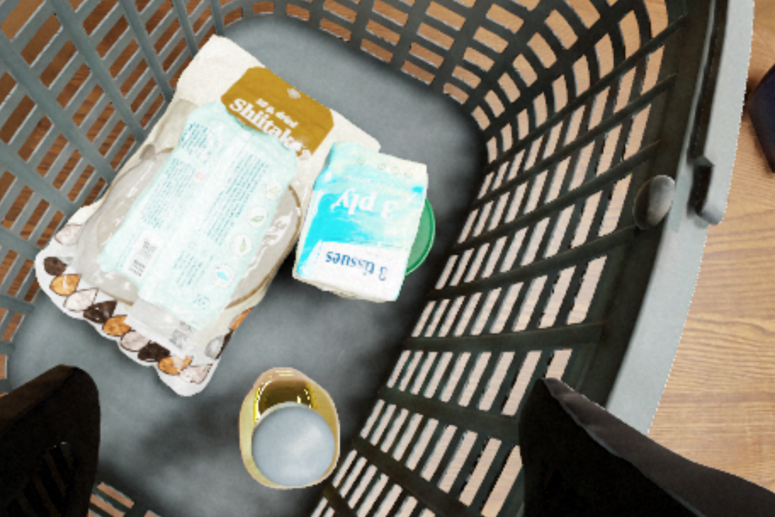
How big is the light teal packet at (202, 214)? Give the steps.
Real size ≈ 12.5 cm
Endpoints: (148, 300), (257, 130)
Apparent size = √((257 - 148)² + (300 - 130)²) = 202 px
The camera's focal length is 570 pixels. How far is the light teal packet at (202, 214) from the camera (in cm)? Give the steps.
Depth = focal length × real size / apparent size = 570 × 12.5 / 202 = 35.3 cm
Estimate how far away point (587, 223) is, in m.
0.438
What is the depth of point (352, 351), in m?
0.371
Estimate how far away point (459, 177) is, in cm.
41.2
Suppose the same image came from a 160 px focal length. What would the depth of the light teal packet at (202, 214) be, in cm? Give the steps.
Depth = focal length × real size / apparent size = 160 × 12.5 / 202 = 9.9 cm
